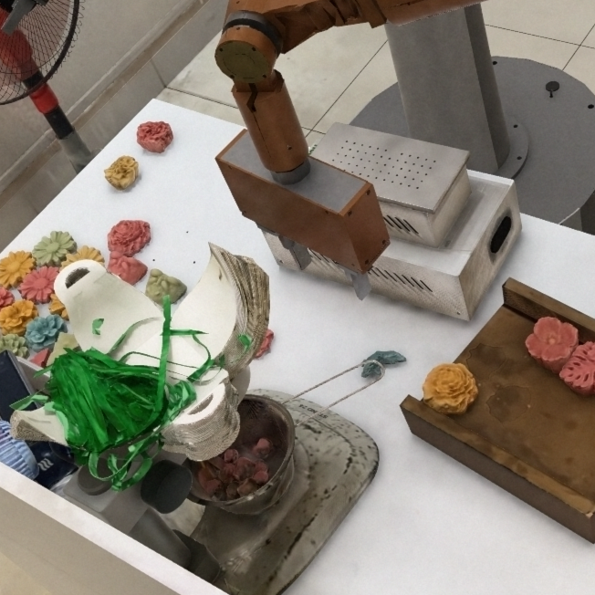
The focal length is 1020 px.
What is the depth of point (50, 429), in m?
0.787
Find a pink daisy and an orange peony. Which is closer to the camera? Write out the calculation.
Pink daisy: at (44, 280), depth ≈ 129.5 cm
Orange peony: at (449, 388), depth ≈ 102.8 cm
Depths: 102.8 < 129.5
Answer: orange peony
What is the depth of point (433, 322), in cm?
115.3
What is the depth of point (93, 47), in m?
2.545
